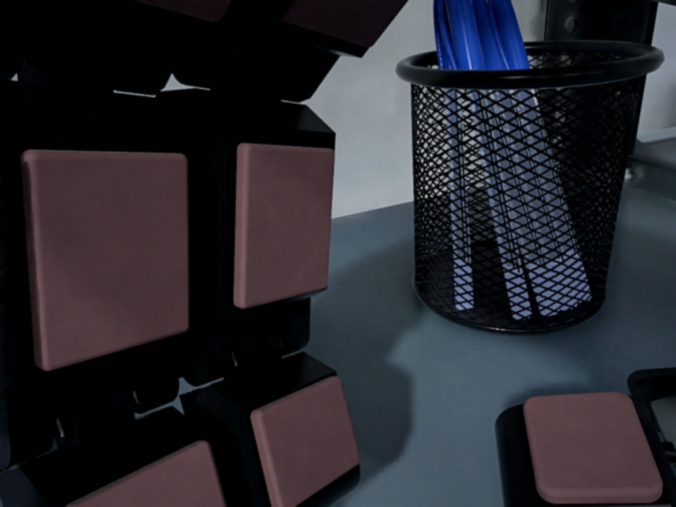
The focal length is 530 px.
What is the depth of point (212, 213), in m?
0.09
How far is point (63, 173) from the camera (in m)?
0.07
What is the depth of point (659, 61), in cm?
16.9
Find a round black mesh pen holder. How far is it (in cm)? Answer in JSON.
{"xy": [491, 286], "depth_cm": 20.0}
